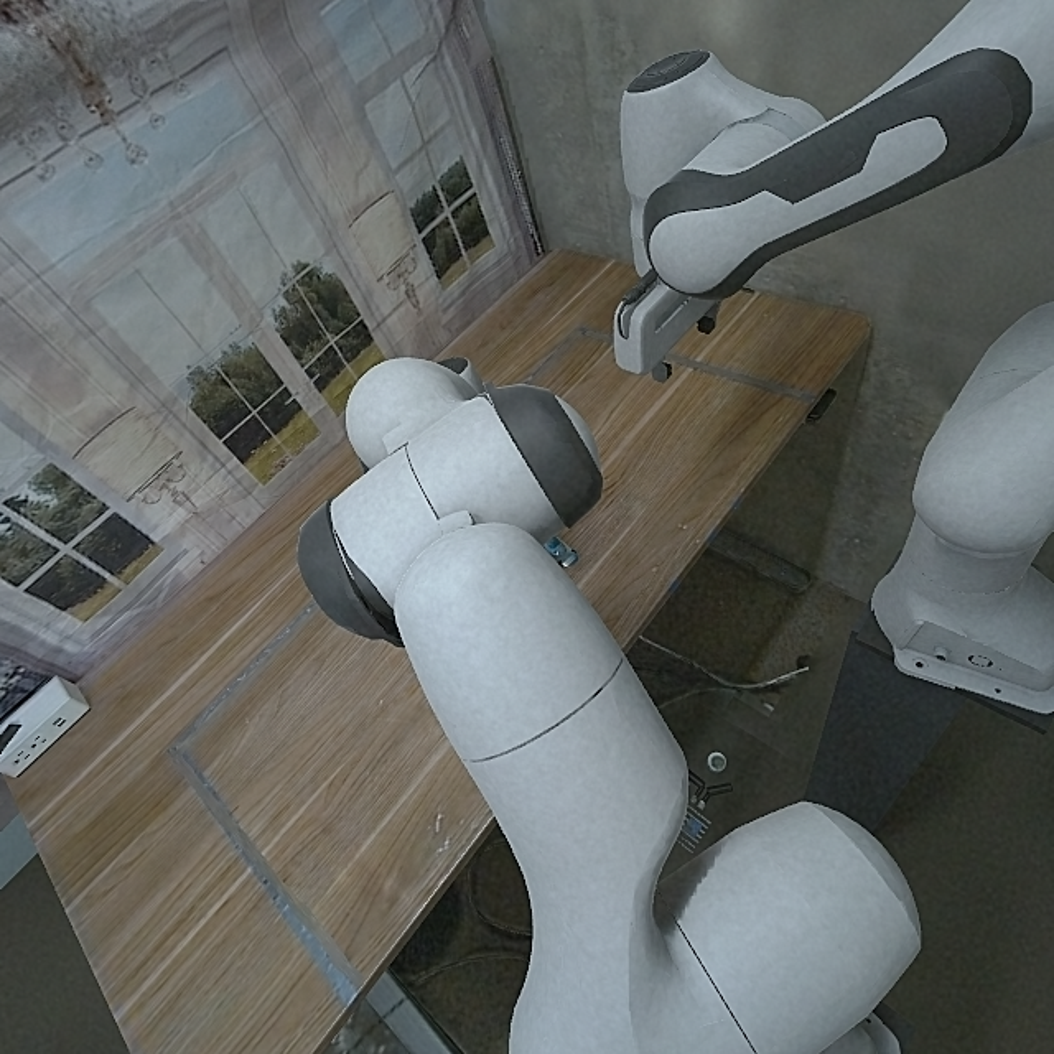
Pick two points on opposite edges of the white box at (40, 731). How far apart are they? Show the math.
True span ≈ 8.1 cm
Edges: (19, 708), (53, 744)
Span in pixels = sqrt((53 - 19)^2 + (744 - 708)^2) = 50 px
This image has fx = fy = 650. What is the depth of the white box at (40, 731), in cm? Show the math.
Distance = focal length * true span / span in pixels = 650 * 8.1 / 50 = 105.3 cm
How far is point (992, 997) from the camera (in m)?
1.23
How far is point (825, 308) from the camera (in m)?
1.18
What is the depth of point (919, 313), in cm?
107.6
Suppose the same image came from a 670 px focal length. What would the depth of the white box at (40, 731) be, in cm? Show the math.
Distance = focal length * true span / span in pixels = 670 * 8.1 / 50 = 108.5 cm
